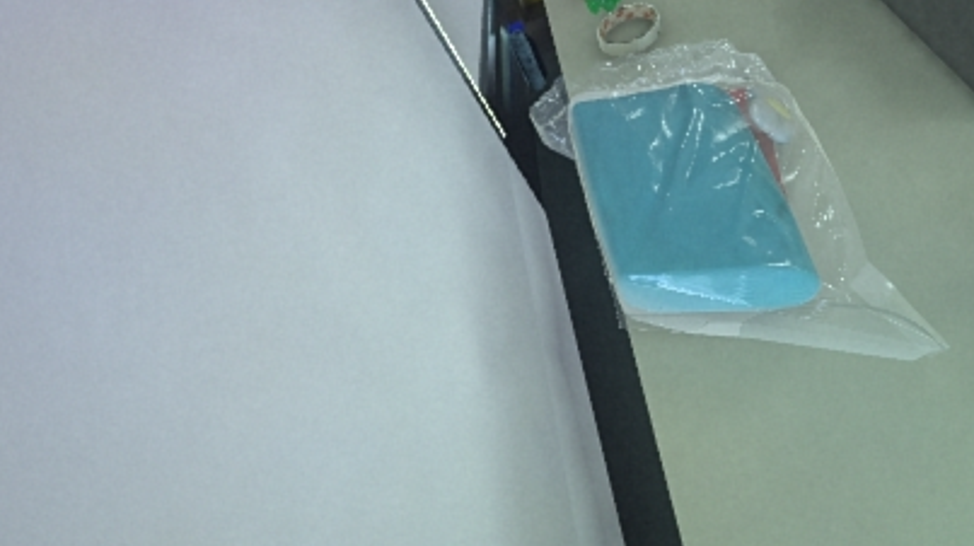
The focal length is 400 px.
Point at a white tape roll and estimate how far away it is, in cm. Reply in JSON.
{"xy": [653, 15], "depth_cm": 55.1}
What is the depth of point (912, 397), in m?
0.275
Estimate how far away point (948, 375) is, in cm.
27.3
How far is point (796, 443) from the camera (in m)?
0.287
